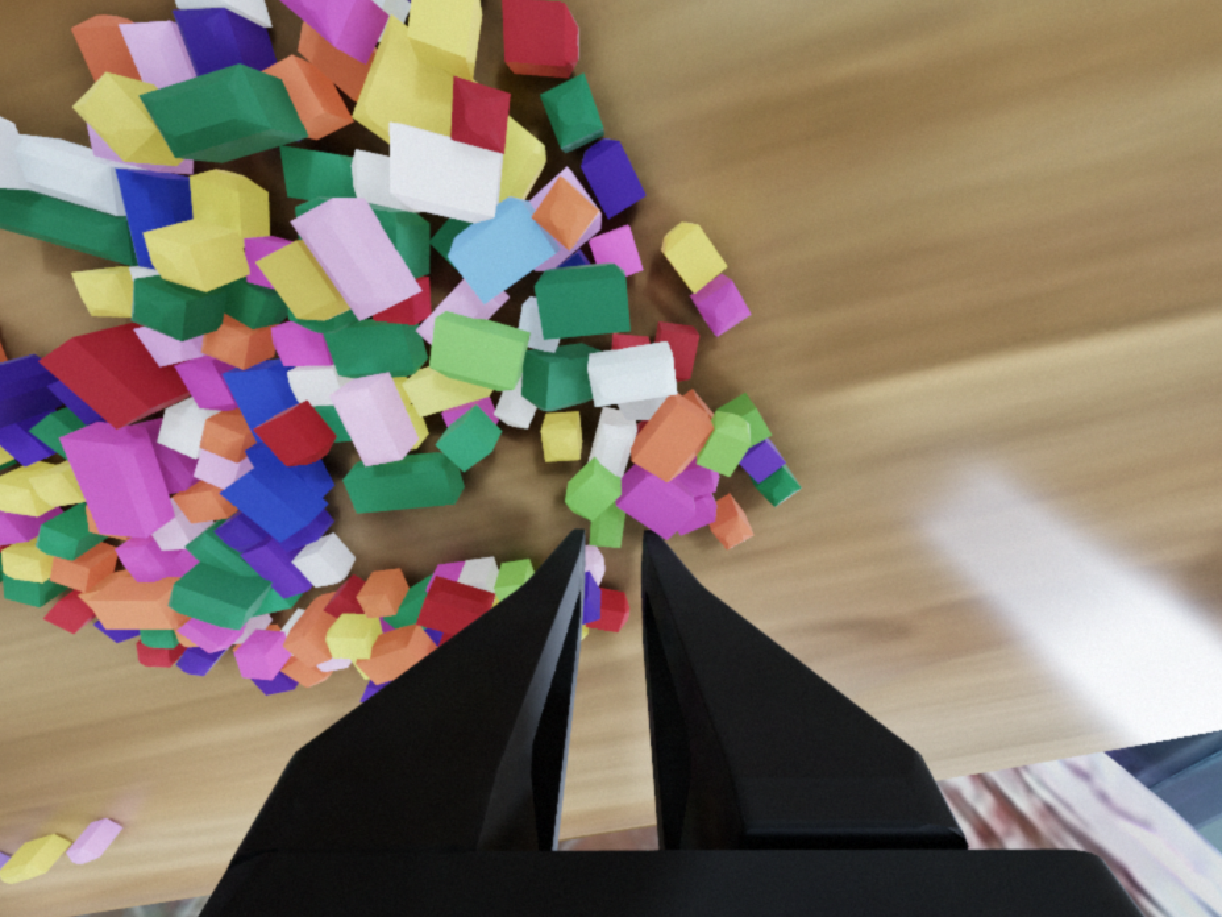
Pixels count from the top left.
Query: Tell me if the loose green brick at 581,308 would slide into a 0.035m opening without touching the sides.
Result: Yes.
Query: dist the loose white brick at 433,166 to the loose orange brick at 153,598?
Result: 0.123m.
